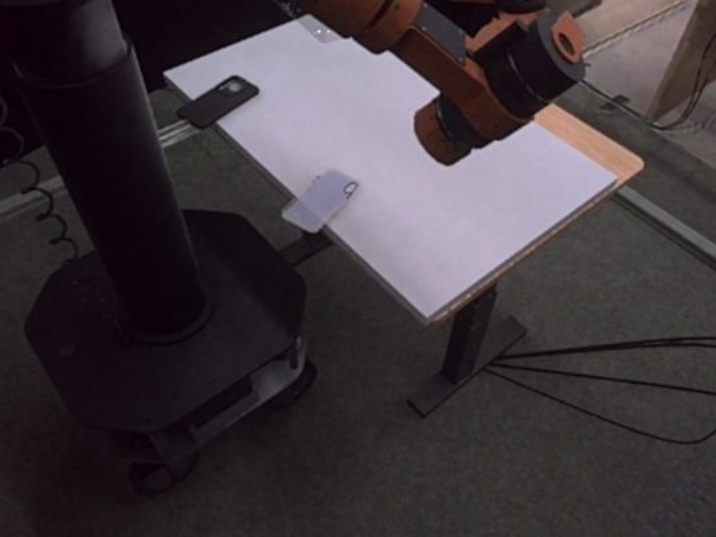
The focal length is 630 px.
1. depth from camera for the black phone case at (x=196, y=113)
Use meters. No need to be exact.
1.2 m
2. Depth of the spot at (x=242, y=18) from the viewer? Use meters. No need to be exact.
2.4 m
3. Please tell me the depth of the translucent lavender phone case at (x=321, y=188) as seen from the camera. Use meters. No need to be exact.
1.1 m
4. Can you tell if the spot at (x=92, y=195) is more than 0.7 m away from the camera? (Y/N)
Y
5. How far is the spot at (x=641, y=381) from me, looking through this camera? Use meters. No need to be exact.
1.6 m
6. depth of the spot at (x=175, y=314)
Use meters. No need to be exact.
1.2 m
